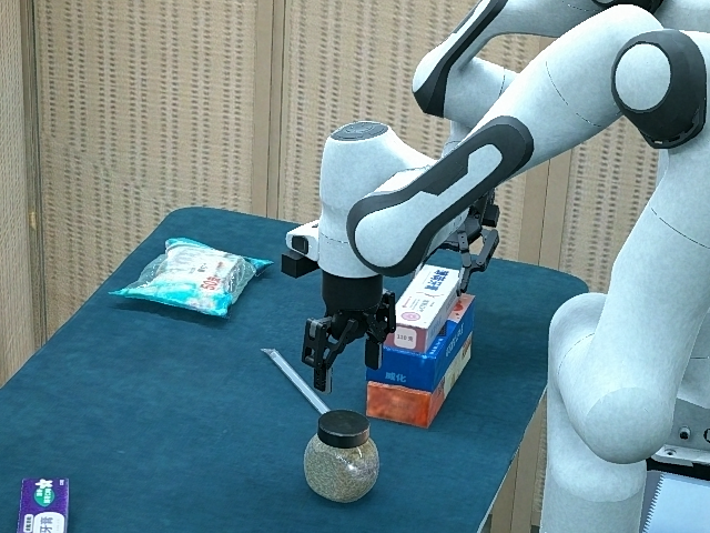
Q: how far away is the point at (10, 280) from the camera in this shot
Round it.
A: 3.7 metres.
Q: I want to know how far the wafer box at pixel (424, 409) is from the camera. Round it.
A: 2.7 metres.
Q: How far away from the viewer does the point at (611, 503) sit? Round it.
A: 2.2 metres.
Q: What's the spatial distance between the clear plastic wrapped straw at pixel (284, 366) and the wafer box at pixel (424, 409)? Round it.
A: 0.2 metres.
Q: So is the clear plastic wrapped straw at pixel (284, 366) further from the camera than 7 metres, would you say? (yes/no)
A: No.
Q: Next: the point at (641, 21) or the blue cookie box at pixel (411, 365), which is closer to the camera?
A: The point at (641, 21).
